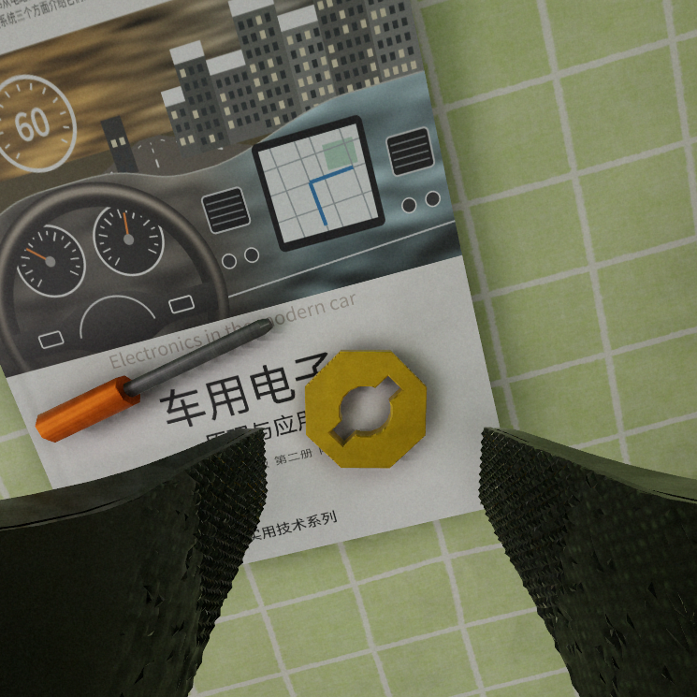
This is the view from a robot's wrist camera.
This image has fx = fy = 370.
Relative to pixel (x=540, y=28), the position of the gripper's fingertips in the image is lower.
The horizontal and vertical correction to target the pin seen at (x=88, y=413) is 10.3 centimeters left and 0.1 centimeters up.
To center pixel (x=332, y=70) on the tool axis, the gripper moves 1.3 centimeters left and 12.0 centimeters up.
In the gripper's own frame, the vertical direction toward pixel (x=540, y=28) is up.
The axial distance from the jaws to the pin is 3.7 centimeters.
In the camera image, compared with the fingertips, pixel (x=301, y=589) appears lower.
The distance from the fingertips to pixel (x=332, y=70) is 13.1 centimeters.
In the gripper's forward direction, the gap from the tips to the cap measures 4.2 centimeters.
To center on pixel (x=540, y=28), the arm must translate right.
